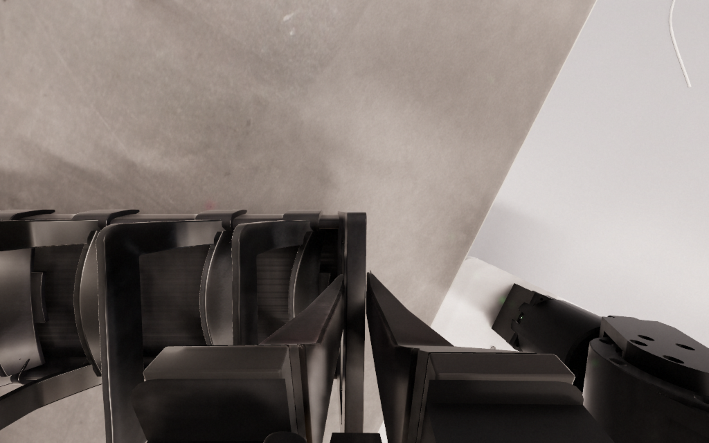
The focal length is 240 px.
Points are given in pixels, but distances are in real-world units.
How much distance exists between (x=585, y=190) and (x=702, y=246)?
573 millimetres

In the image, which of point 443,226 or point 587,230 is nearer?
point 443,226

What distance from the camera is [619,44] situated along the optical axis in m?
0.968

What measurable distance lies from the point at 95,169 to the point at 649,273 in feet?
5.663

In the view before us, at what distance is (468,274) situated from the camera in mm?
241

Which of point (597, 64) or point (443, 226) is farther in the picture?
point (597, 64)

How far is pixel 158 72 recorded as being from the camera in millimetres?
224

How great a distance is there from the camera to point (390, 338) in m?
0.070

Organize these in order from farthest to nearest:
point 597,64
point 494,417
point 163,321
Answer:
point 597,64
point 163,321
point 494,417

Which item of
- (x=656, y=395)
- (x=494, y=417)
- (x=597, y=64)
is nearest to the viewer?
(x=494, y=417)

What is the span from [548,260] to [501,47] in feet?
3.581

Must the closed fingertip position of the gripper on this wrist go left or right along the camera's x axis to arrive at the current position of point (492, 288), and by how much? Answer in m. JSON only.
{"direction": "right", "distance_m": 0.138}

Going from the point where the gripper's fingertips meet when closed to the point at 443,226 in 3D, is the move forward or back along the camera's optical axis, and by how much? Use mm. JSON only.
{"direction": "forward", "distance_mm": 113}

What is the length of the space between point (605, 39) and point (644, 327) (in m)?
1.419

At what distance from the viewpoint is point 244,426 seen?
46 millimetres

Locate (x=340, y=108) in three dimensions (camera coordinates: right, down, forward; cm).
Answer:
(-1.4, -10.8, 22.8)

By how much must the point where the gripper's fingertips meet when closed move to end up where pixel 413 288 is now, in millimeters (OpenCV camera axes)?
(59, 35, 116)

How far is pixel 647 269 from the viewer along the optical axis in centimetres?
102.4

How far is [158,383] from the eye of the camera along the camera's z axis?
0.140 feet

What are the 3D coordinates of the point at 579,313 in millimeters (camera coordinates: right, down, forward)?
(169, 69, 180)

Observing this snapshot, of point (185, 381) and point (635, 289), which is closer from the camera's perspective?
point (185, 381)

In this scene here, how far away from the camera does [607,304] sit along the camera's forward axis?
103.0cm

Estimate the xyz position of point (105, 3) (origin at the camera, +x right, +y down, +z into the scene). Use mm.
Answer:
(-228, -199, 219)

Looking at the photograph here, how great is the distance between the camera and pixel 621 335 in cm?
12.9

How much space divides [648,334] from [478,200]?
0.139 metres

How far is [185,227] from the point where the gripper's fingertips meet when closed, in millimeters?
102

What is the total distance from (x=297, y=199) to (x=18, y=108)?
27.1 cm
